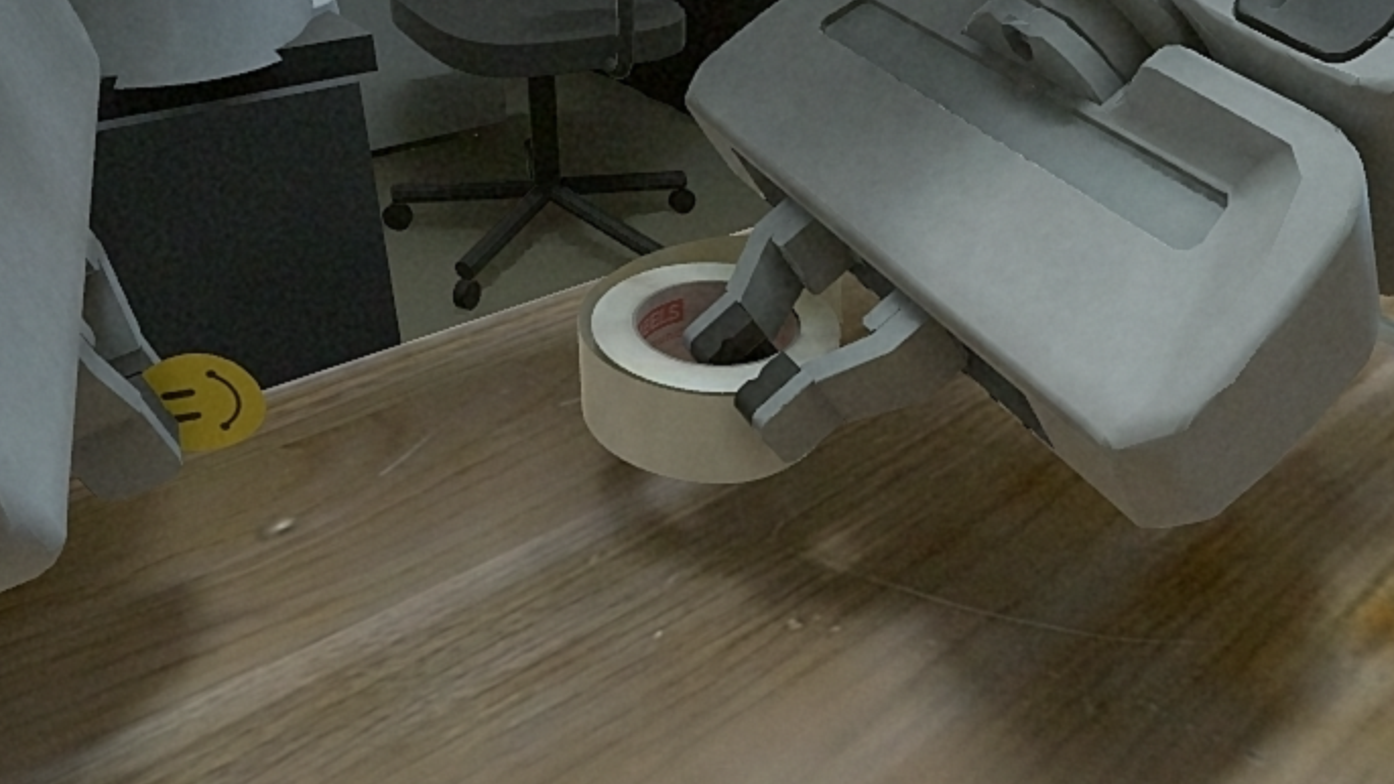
<question>how wide would u say the yellow smiley-face sticker @ (196, 397) is</question>
<answer>1.9 cm</answer>
